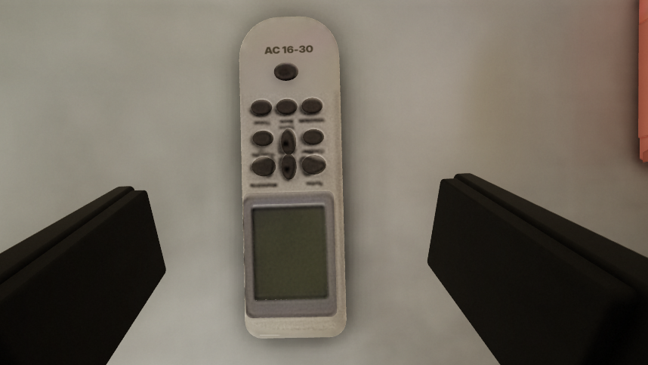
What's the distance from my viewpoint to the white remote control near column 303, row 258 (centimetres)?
12.5 cm
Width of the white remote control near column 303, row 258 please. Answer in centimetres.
4.1 cm
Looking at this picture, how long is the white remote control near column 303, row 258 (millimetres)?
130 mm
